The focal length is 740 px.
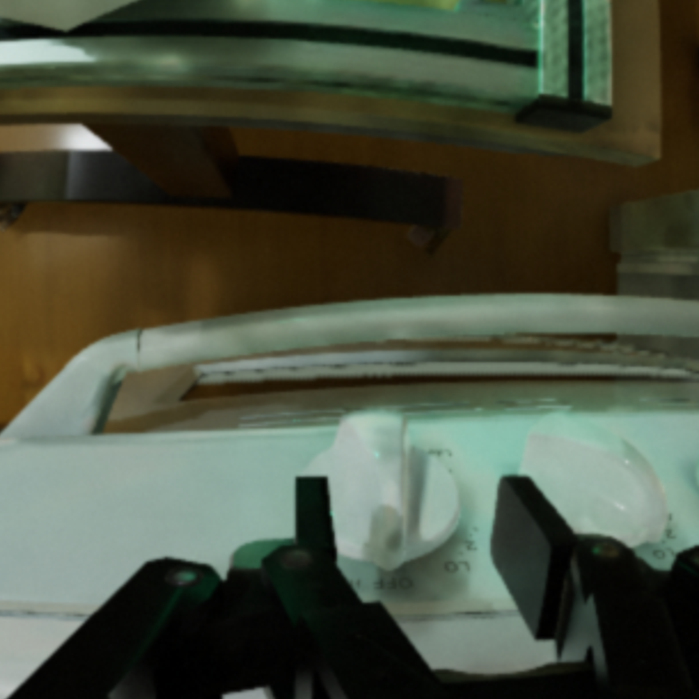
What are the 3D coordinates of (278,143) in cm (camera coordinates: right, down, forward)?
(-10.0, -30.4, 106.1)

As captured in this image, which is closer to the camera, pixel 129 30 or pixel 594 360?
pixel 129 30

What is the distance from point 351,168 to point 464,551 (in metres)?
0.761

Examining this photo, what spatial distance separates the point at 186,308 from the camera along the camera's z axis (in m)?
1.067

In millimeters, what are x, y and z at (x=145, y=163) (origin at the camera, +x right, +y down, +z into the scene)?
(-185, -174, 655)

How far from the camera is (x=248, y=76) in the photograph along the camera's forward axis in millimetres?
322

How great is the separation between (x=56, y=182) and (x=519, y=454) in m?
0.805

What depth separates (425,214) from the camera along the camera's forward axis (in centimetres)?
95.2

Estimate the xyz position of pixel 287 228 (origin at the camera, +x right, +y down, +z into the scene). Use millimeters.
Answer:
(-88, -177, 1072)

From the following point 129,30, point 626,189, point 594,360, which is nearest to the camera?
point 129,30

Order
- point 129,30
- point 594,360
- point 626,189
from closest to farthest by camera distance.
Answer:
point 129,30 < point 594,360 < point 626,189

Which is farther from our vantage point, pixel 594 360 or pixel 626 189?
pixel 626 189

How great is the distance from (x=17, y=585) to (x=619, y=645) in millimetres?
172

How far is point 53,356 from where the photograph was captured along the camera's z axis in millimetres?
1053

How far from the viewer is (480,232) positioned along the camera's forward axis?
1097 mm

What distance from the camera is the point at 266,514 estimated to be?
232 mm

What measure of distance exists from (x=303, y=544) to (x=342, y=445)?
10.2 cm

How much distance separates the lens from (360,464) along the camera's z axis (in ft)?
0.703

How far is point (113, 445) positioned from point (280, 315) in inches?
3.78

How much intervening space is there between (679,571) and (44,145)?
1101 millimetres

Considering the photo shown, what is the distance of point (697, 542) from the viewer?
225 mm

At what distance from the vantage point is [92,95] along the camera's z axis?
1.114ft
